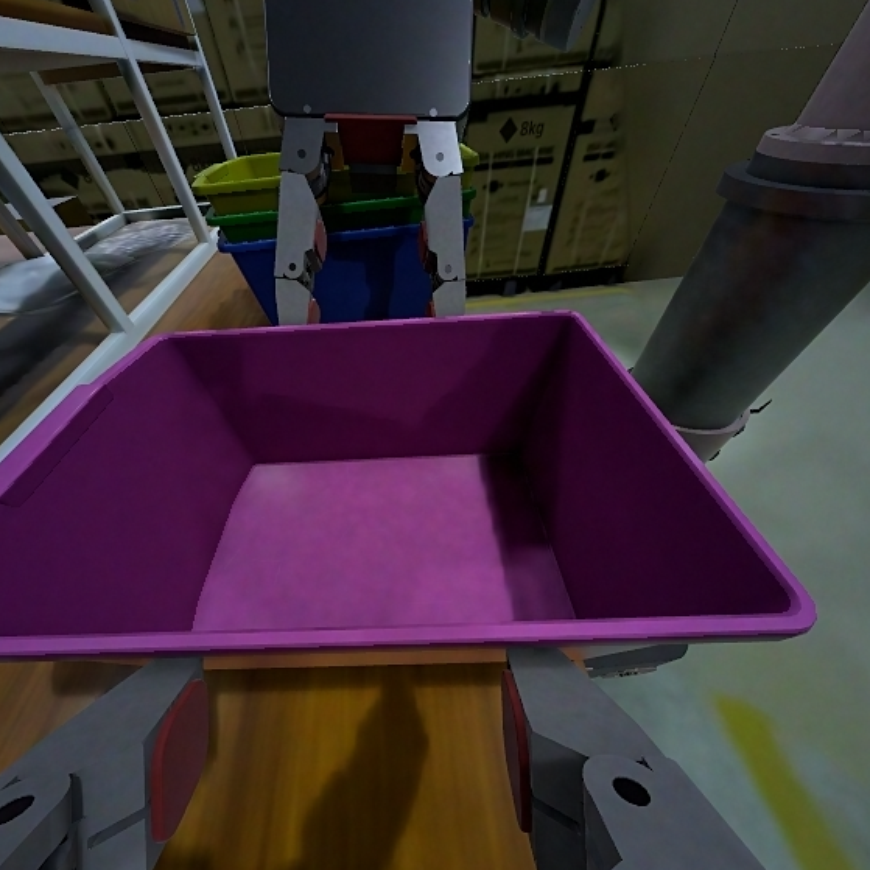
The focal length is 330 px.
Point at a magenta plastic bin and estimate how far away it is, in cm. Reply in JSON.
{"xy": [508, 517], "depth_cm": 28.7}
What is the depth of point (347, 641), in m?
0.105
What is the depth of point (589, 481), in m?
0.217
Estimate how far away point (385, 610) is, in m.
0.242
